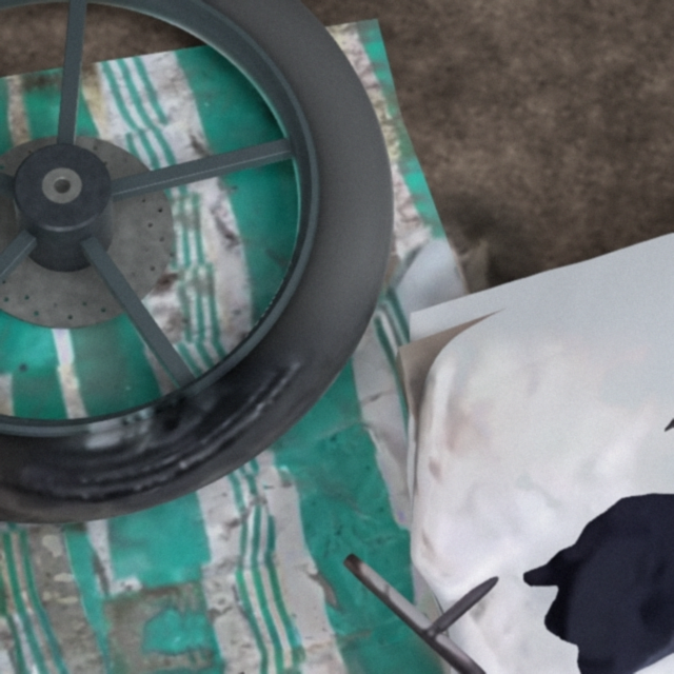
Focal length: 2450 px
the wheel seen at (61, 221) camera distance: 1.98 m
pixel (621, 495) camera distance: 1.81 m
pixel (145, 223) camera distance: 2.07 m
